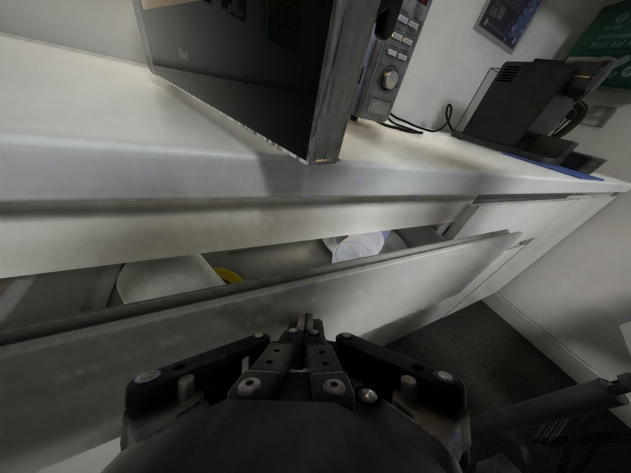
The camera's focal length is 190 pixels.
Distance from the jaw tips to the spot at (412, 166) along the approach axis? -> 3.7 cm.
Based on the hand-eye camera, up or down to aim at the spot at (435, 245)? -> Move the hand up.
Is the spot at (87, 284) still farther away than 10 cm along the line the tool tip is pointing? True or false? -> False
